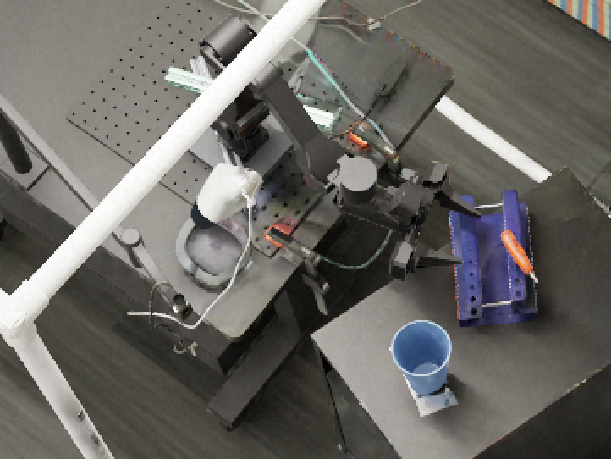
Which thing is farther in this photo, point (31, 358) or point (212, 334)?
point (212, 334)

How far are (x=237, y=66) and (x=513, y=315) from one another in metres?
0.932

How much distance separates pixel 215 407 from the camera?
4611mm

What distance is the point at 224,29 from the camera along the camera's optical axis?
3.550 m

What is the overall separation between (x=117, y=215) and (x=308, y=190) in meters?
1.077

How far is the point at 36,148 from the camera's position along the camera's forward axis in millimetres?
3640

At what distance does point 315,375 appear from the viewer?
472.5 cm

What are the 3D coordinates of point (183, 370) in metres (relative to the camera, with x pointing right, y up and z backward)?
(-0.247, -0.285, -4.764)

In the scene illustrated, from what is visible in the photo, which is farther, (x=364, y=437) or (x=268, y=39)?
(x=364, y=437)

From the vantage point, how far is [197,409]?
15.499 ft

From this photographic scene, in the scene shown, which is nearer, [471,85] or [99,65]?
[99,65]

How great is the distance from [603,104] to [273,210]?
4.075 ft

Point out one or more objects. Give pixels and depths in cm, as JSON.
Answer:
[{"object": "blue cup", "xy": [408, 346], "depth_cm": 359.2}]

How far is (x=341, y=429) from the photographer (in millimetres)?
4019

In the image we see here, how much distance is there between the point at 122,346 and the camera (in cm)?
480.3

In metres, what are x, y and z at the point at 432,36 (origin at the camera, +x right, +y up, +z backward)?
(0.272, 0.413, -5.027)

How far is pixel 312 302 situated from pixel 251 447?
326 mm

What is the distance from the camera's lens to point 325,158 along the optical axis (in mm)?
3592
